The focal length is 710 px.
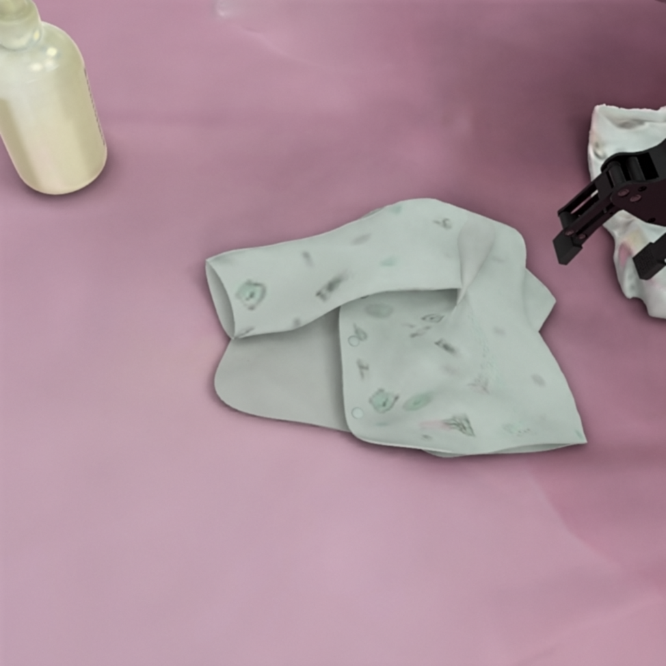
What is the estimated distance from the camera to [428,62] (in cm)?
66.7

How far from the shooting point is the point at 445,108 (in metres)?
0.634

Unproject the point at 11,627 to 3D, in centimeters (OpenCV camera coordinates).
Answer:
(-18.1, 16.6, 39.8)

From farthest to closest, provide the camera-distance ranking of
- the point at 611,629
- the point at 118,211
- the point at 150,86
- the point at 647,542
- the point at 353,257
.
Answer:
the point at 150,86
the point at 118,211
the point at 353,257
the point at 647,542
the point at 611,629

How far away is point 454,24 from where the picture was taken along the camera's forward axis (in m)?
0.698

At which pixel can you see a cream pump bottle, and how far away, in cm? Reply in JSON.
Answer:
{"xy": [56, 99], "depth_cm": 49.3}

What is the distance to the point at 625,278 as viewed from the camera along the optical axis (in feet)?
1.723

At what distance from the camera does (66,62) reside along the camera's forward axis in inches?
19.20

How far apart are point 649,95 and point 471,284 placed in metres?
0.307

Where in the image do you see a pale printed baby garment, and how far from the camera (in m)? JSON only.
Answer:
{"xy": [469, 346], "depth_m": 0.480}

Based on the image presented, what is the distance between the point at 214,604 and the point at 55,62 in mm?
370

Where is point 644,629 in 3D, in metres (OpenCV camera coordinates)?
(0.179, 0.170, 0.406)

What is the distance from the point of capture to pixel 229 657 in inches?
15.46

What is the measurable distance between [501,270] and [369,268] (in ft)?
0.331

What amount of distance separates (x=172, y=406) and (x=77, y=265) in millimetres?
144

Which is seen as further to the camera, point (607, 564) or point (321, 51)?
point (321, 51)

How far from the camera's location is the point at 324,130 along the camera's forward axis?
0.615 metres

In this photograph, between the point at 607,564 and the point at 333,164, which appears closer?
the point at 607,564

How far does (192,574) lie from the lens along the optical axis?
416 millimetres
